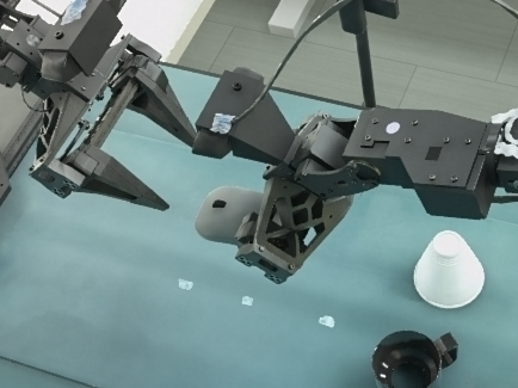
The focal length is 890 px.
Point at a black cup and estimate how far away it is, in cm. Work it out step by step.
Location: (400, 350)
Edges: (372, 368), (441, 372)
Apparent size = √((441 - 372)² + (372 - 368)²) = 69 px
True size ≈ 7.6 cm
Distance from the camera = focal length · true size / apparent size = 890 · 7.6 / 69 = 98.0 cm
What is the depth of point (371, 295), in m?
1.040
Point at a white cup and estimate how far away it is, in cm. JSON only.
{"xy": [450, 273], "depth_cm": 98.2}
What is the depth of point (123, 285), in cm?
108.3
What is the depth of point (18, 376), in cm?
103.4
